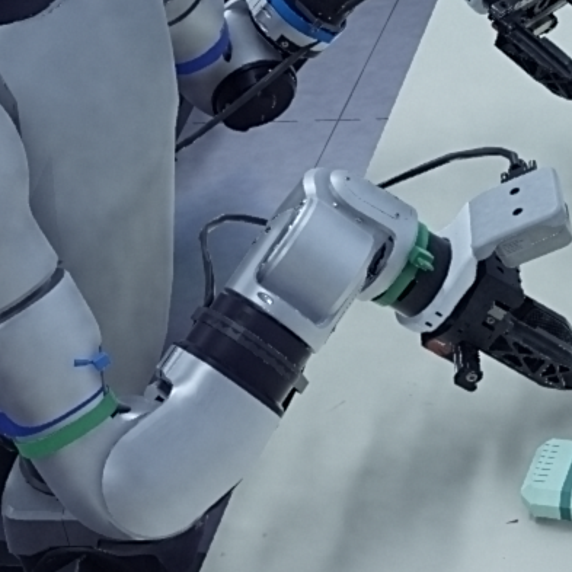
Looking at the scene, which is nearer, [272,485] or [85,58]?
[85,58]

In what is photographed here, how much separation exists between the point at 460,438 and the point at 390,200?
0.161 m

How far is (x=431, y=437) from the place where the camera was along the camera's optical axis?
1.043 metres

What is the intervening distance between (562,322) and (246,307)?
22.0 cm

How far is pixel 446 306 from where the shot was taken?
0.971 metres

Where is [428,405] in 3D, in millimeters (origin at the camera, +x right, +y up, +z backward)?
(87, -73, -1068)

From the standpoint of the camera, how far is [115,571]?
1.139 m

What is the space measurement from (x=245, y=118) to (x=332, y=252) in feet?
1.138

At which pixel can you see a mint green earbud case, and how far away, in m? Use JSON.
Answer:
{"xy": [568, 475], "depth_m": 0.960}

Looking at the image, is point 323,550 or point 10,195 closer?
point 10,195

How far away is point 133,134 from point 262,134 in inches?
79.70

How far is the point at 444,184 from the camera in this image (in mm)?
1273

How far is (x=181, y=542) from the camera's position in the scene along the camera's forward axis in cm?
115.5

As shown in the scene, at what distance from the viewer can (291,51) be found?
3.968 feet

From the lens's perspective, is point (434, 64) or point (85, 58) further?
point (434, 64)

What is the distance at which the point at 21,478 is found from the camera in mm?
1153

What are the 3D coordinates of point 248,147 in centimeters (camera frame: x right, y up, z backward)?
(-6.3, 23.2, -295.0)

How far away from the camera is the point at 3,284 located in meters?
0.838
